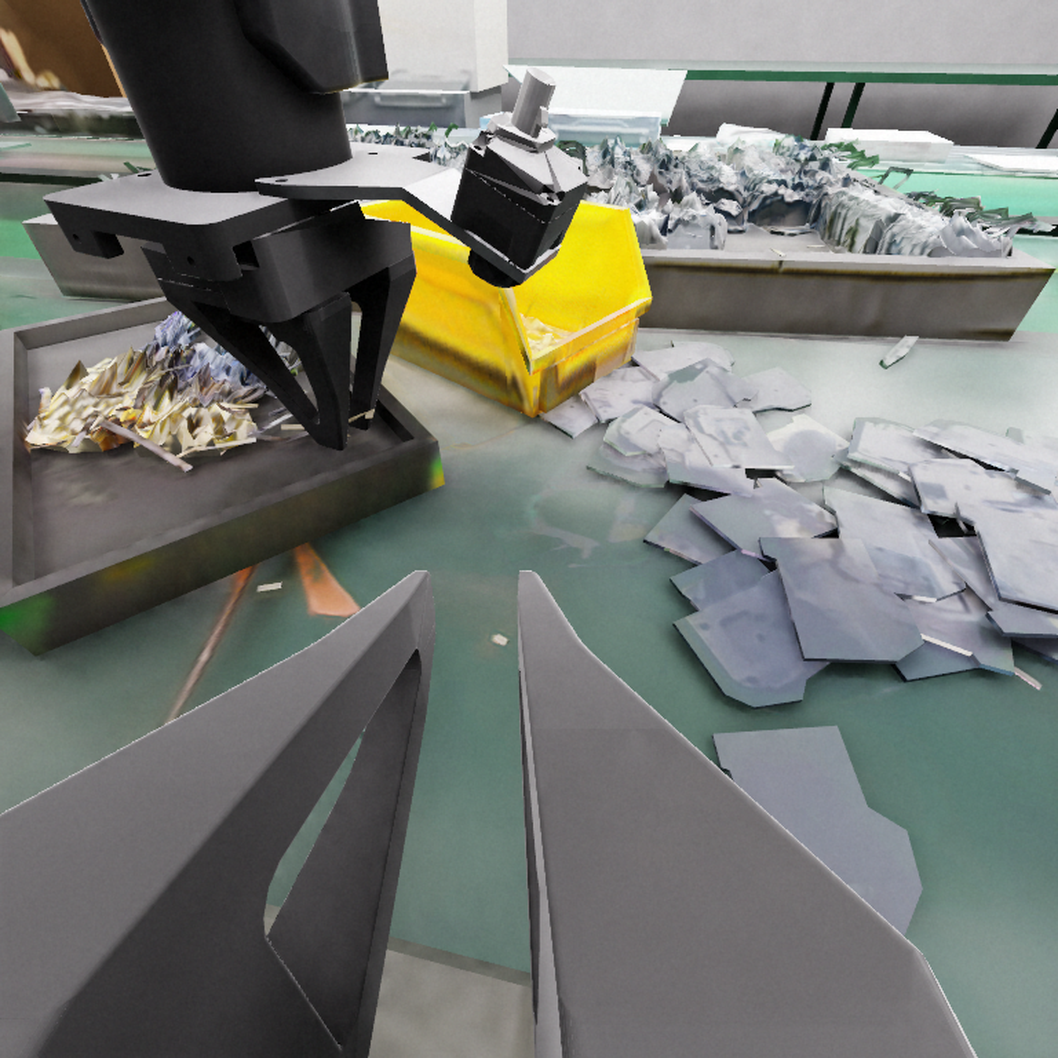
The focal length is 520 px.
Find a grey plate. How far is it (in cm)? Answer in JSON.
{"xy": [903, 565], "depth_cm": 18.8}
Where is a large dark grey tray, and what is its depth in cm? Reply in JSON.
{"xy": [883, 303], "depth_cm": 32.0}
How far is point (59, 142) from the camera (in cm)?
95.9
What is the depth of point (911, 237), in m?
0.334
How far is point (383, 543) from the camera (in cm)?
20.7
